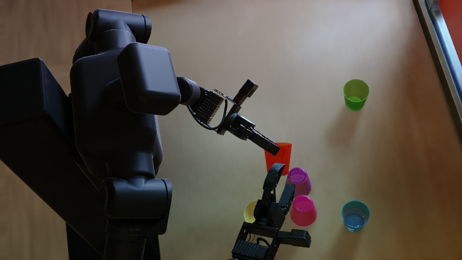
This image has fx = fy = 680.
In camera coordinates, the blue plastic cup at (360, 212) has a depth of 1.9 meters.
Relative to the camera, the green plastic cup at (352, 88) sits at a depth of 2.1 meters.
